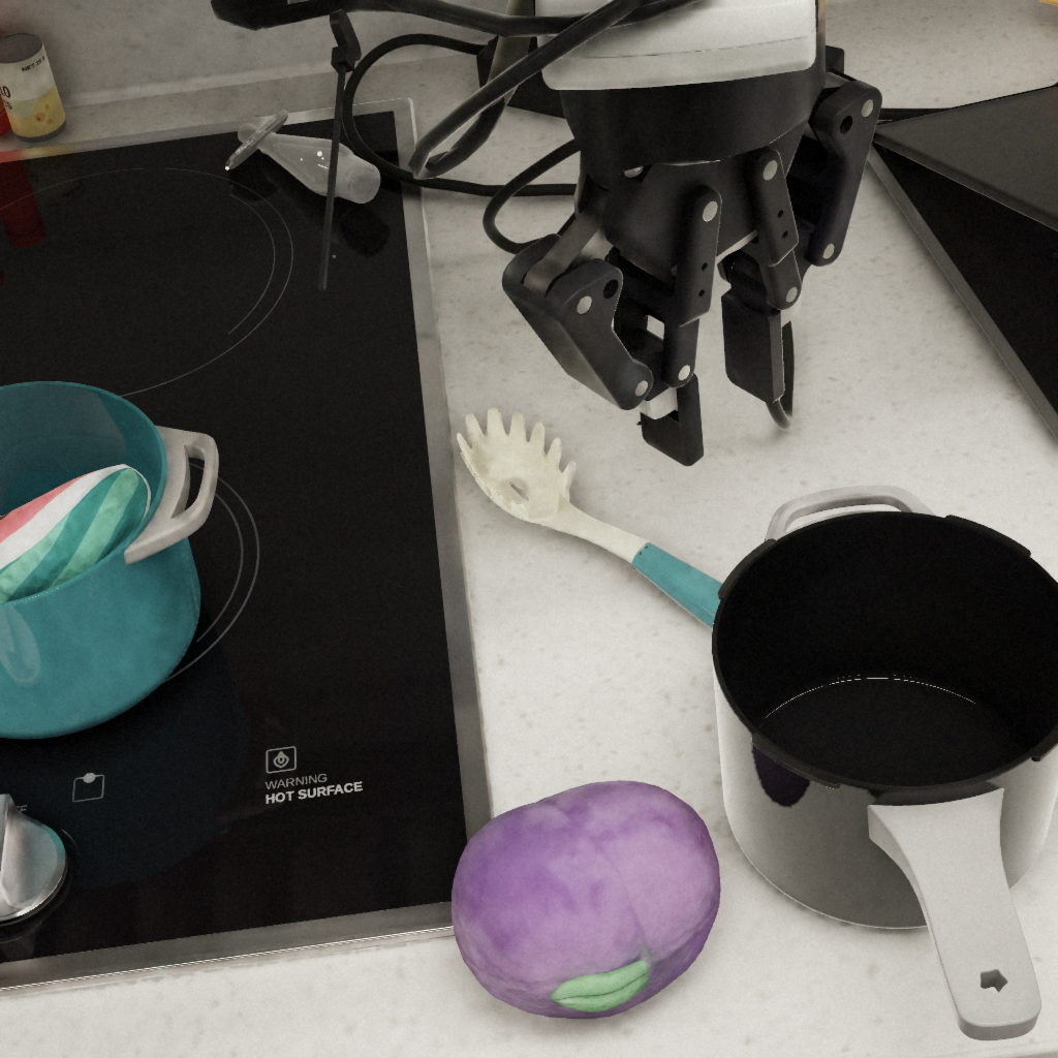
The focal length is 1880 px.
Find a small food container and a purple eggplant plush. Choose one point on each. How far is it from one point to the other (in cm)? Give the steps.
Small food container: pixel (31, 91), depth ≈ 94.4 cm
Purple eggplant plush: pixel (565, 868), depth ≈ 55.0 cm
Offset in the image plane ≈ 41.3 cm
Depth offset = 94.4 − 55.0 = 39.4 cm
Distance = √(offset in the image plane² + depth offset²) = √(41.3² + 39.4²) = 57.1 cm
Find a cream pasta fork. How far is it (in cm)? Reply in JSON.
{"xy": [695, 589], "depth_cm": 69.2}
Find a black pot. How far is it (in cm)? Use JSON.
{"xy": [835, 627], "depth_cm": 65.1}
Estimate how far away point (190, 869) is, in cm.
63.3
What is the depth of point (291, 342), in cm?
82.6
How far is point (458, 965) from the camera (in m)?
0.604
